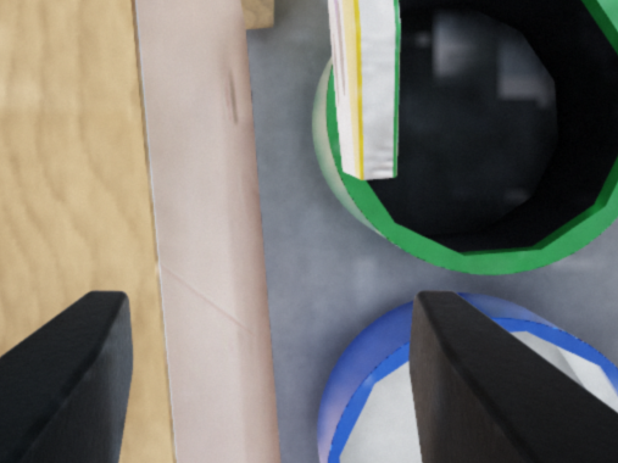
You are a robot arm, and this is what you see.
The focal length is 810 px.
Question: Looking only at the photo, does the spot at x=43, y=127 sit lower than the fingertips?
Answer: No

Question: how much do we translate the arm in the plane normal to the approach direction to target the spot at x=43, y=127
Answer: 41mm to the left and 1mm up

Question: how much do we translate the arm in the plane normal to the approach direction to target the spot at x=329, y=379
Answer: 23mm to the right and 133mm down

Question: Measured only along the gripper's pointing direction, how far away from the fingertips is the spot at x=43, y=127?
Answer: About 63mm

